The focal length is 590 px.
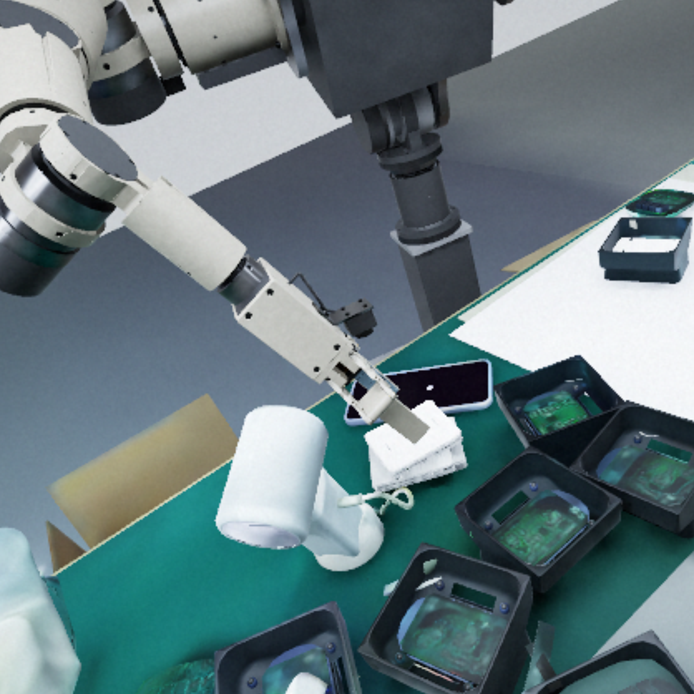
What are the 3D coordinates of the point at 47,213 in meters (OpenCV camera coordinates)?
(-0.187, -0.083, 0.404)

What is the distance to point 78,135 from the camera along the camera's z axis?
401 mm

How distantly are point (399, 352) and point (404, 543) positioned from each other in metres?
0.298

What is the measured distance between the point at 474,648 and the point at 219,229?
0.341 m

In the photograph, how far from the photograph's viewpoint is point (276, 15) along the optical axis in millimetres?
840

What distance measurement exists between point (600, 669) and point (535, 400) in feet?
0.908

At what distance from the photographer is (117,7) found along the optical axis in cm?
84.3

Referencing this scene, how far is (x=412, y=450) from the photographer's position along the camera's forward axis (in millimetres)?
539

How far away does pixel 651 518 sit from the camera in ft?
1.302

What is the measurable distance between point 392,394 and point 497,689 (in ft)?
0.702

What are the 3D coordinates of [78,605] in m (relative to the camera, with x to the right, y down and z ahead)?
(-0.249, 0.245, 0.567)

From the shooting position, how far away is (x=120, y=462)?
1068 millimetres

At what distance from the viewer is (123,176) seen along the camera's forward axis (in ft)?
1.342

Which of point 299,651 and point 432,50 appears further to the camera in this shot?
point 432,50

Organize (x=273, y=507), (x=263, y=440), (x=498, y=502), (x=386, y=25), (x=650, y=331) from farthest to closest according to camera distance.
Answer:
(x=386, y=25) → (x=650, y=331) → (x=498, y=502) → (x=263, y=440) → (x=273, y=507)

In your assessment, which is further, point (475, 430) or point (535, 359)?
point (535, 359)

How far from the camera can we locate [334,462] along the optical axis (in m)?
0.613
